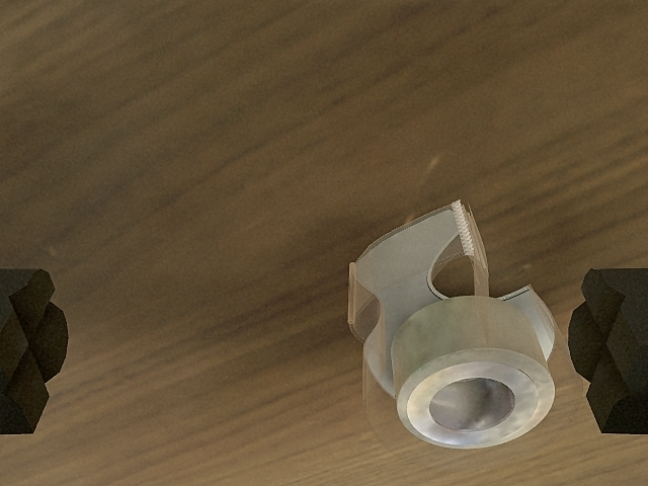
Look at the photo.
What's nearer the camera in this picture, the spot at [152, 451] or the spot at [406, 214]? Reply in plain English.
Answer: The spot at [406, 214], I think.
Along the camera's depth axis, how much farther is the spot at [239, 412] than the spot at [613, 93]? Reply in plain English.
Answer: About 69 millimeters.
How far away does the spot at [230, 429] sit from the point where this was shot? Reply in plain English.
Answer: Depth: 216 millimeters.
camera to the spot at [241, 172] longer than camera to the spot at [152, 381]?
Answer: no
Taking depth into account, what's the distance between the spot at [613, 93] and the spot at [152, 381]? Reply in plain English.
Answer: About 153 millimeters apart.
